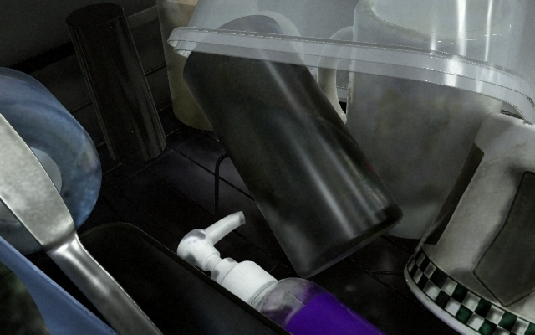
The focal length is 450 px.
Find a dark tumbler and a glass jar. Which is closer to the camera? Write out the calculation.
Dark tumbler: at (326, 182), depth ≈ 21.2 cm
Glass jar: at (119, 71), depth ≈ 29.4 cm
Compare the depths: 21.2 < 29.4
Closer to the camera: dark tumbler
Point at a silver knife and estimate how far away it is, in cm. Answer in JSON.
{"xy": [46, 215], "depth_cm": 14.1}
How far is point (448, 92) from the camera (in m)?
0.203
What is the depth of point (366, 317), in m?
0.267
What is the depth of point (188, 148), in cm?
39.8
